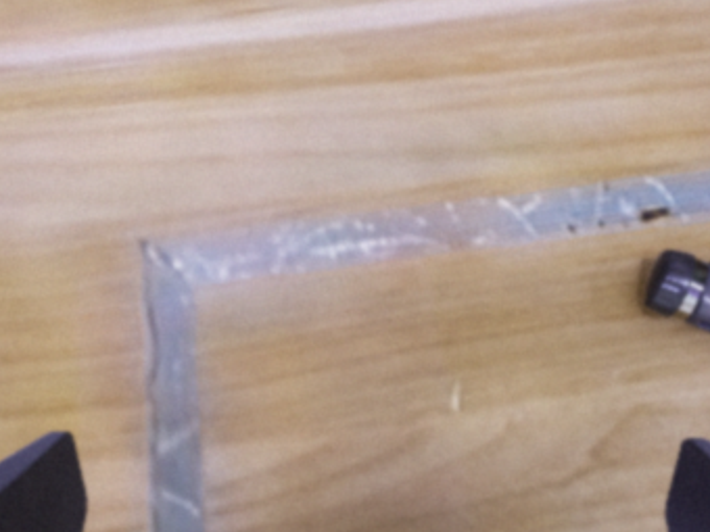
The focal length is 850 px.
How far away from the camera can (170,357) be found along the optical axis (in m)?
0.304

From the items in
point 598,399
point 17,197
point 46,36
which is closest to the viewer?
point 598,399

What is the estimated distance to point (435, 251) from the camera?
0.319m

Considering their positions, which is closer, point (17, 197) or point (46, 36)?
point (17, 197)

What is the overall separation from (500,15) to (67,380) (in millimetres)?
225

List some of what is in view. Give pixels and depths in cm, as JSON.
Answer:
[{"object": "black grip strengthener", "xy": [688, 284], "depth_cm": 28.8}]

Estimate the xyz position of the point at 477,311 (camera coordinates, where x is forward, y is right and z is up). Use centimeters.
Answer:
(31.0, 4.4, -1.7)

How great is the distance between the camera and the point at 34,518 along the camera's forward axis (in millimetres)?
100

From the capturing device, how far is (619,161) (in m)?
0.333

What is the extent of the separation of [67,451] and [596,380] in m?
0.225

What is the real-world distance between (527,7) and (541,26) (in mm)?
11

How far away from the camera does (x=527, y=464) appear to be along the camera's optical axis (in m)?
0.288

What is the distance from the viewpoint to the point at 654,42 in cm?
35.4

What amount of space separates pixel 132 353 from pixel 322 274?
7.5 cm

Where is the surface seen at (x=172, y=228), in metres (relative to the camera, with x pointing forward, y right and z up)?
(0.323, -0.070, 0.014)

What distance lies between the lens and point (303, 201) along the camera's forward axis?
1.074 feet

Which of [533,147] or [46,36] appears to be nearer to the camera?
[533,147]

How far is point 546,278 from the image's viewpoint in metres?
0.314
